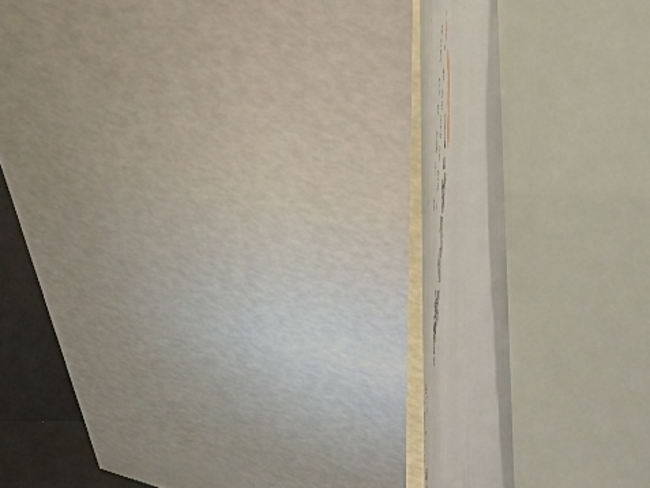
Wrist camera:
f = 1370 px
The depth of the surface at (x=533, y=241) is 100 millimeters.
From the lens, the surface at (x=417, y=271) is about 1179 millimeters away.
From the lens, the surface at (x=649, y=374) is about 95 millimeters away.
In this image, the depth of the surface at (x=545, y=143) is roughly 103 millimeters.
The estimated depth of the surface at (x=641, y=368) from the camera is 96 millimeters.
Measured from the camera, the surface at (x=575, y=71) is 105 millimeters away.
